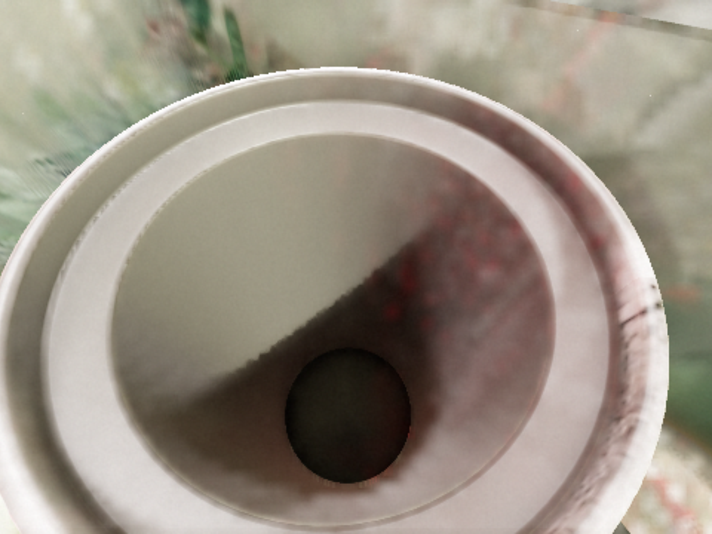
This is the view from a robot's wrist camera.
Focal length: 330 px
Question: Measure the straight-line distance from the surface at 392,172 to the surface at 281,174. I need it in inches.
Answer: 1.0 inches.

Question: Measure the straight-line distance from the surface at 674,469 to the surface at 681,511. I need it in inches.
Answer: 0.6 inches.

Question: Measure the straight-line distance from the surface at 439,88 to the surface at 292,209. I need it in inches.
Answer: 1.7 inches.

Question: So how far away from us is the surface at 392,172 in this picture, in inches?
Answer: 3.0 inches.

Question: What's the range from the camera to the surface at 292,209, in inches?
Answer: 3.4 inches.

